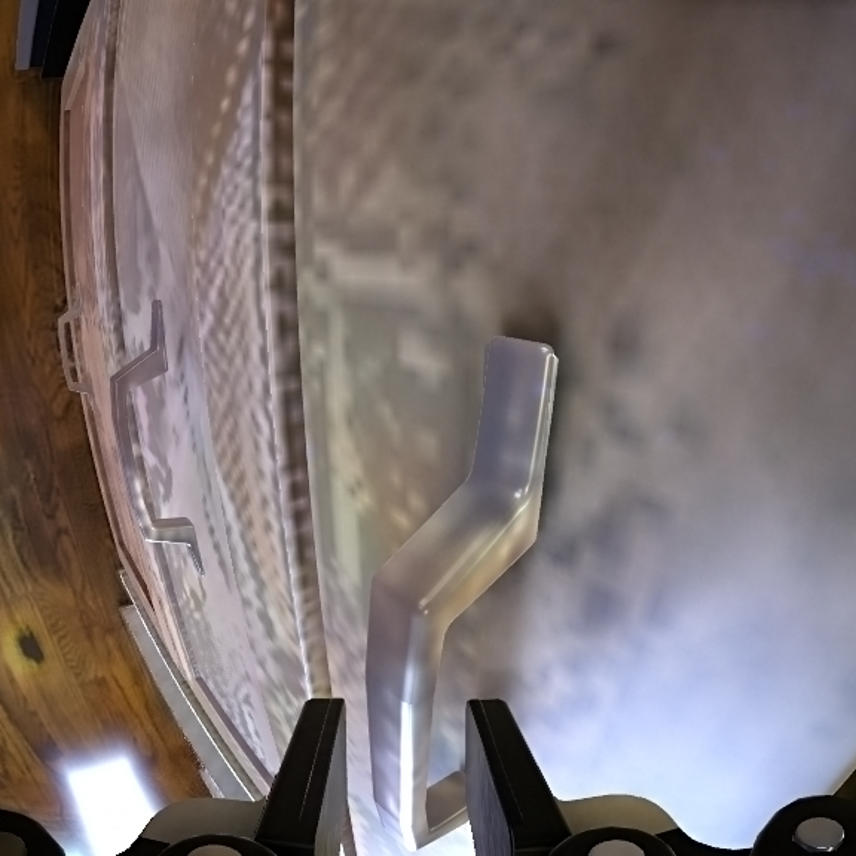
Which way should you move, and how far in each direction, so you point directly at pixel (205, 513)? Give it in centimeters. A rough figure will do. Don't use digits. nine centimetres left, two centimetres up
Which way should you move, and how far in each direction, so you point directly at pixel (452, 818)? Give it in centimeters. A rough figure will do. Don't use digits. one centimetre right, three centimetres down
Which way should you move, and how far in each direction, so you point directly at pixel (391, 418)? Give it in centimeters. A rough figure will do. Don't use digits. zero centimetres left, six centimetres up
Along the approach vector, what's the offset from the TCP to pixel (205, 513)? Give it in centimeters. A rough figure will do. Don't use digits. seventeen centimetres
